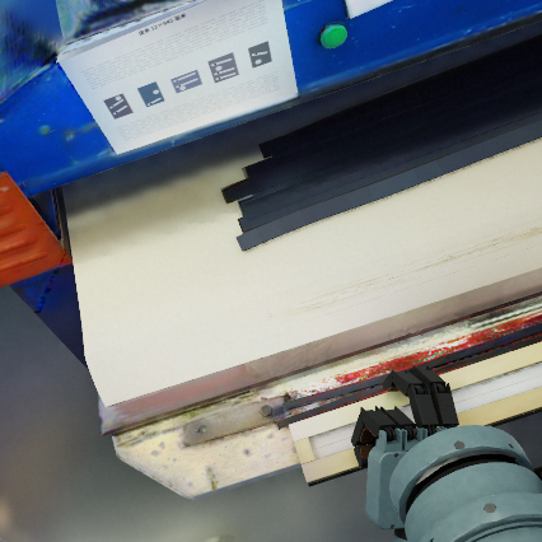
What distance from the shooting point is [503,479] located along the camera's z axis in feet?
1.543

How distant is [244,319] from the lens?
1.093 metres

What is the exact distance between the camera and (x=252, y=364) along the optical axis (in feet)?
3.474

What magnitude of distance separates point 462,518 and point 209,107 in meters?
0.773

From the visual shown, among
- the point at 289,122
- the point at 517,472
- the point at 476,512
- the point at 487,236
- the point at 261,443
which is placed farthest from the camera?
the point at 289,122

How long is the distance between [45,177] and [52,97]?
15.1cm

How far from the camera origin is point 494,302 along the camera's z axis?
1049 mm

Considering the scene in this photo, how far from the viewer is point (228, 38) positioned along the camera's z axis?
3.298ft

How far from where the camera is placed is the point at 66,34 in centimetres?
94.5

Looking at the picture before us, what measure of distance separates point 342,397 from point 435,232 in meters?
0.275

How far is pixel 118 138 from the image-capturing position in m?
1.094

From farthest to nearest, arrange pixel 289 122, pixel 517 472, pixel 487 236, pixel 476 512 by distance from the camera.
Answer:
pixel 289 122, pixel 487 236, pixel 517 472, pixel 476 512

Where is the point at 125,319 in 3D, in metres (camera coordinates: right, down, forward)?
(-0.214, 0.072, 1.125)

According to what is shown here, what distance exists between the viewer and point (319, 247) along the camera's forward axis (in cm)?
113.3

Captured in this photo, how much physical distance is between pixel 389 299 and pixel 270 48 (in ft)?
1.230

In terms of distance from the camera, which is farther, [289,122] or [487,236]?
[289,122]

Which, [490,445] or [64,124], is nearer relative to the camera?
[490,445]

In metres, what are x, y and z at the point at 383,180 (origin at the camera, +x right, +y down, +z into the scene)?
(0.168, -0.136, 1.171)

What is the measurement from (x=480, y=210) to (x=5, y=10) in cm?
72.0

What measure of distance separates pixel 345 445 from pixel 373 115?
21.04 inches

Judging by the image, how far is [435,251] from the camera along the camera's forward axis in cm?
110.0

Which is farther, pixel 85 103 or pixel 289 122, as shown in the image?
pixel 289 122

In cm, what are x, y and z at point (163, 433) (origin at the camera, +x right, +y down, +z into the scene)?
(-14.7, 22.2, 104.6)
